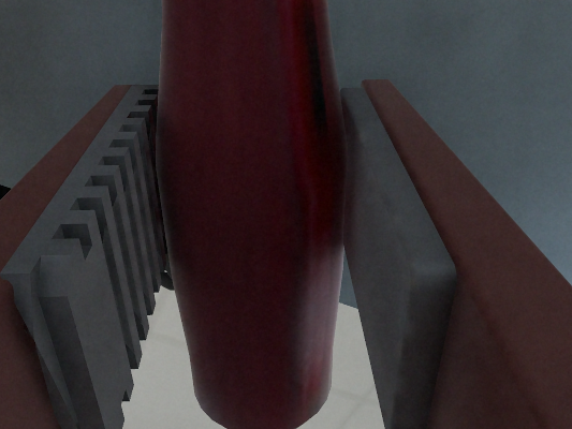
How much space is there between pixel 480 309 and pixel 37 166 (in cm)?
4.0

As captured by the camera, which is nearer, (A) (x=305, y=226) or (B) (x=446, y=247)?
(B) (x=446, y=247)

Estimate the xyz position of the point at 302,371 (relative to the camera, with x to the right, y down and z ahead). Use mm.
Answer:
(2, 22, 73)

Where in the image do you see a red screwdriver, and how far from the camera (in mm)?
(266,250), 60 mm

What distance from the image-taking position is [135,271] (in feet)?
0.173

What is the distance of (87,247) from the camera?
4.0 cm

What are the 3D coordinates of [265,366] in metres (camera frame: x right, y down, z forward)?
(-0.003, 0.020, 0.070)

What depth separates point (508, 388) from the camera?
0.028 m

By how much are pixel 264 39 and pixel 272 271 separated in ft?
0.086

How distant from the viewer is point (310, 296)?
66mm

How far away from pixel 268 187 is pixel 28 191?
0.023m

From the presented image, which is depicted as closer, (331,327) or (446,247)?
(446,247)

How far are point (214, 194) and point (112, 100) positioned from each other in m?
0.019

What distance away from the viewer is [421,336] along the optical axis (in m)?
0.038

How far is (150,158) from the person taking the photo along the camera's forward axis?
0.198 feet

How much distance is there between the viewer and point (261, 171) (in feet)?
0.182

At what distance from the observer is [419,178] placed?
1.80 inches
